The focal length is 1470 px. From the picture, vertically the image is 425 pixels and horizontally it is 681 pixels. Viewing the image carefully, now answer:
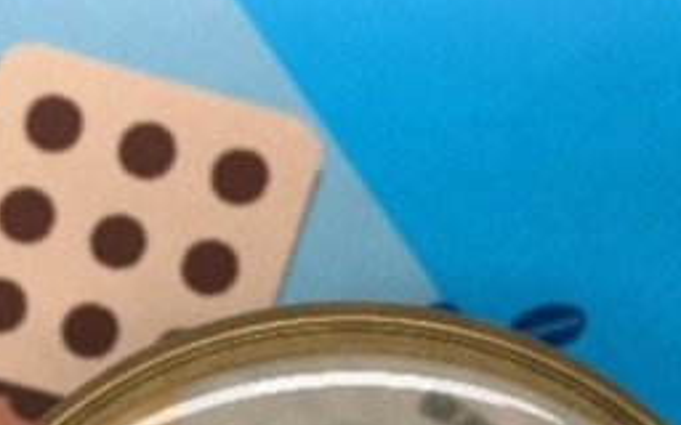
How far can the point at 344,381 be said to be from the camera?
121 mm

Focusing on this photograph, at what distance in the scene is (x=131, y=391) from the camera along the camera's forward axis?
12.7cm

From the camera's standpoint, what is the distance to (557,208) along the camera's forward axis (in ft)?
0.520

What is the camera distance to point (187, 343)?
12.7cm

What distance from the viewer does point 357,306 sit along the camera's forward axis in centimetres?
12.7

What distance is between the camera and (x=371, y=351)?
12.2cm

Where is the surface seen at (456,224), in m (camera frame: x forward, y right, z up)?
(0.158, 0.012, -0.001)

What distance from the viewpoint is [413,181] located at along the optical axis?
15.8 centimetres

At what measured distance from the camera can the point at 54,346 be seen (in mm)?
159

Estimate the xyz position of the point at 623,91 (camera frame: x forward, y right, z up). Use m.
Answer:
(0.157, 0.030, 0.013)

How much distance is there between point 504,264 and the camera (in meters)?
0.159

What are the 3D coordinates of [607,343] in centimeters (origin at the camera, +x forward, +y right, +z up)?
(16.1, 2.9, -1.4)
